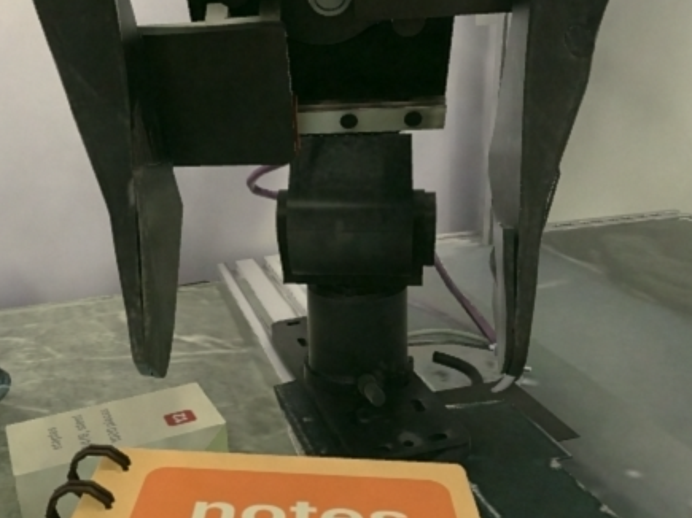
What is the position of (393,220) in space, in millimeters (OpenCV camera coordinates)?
(24, -20, 396)

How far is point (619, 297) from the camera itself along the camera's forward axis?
63.7 centimetres

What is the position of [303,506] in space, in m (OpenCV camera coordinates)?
(-0.008, 0.046, 0.137)

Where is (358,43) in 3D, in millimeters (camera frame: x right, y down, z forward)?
(3, -64, 232)

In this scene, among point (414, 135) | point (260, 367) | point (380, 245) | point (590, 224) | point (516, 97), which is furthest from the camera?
point (590, 224)

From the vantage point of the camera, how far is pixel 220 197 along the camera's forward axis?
0.718 metres

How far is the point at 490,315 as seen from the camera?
1.956 feet

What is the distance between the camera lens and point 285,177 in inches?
29.16

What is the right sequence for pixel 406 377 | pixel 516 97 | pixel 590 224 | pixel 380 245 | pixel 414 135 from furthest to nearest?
pixel 590 224, pixel 414 135, pixel 406 377, pixel 380 245, pixel 516 97

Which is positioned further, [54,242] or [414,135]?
[414,135]

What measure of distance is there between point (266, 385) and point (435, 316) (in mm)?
164

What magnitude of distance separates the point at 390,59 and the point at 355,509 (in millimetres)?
146

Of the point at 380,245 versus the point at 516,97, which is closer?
the point at 516,97

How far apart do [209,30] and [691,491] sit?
316mm

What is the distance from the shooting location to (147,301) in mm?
182

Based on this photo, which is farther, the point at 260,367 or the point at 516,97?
the point at 260,367

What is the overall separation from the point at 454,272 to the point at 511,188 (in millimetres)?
508

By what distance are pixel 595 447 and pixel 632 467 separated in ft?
0.075

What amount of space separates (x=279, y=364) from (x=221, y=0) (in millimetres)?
339

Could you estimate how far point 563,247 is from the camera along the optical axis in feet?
2.558

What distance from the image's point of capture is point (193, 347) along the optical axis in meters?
0.549

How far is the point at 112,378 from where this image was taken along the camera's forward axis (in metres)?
0.500

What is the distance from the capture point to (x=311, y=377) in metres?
0.458
